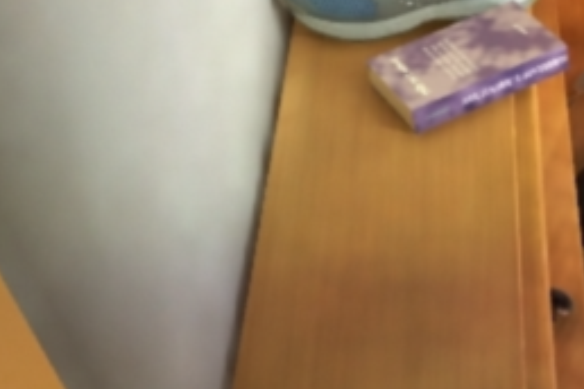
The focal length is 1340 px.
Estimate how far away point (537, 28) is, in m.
1.28
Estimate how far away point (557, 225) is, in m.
1.20
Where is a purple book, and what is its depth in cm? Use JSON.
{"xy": [508, 46], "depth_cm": 127.1}
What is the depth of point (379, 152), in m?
1.23
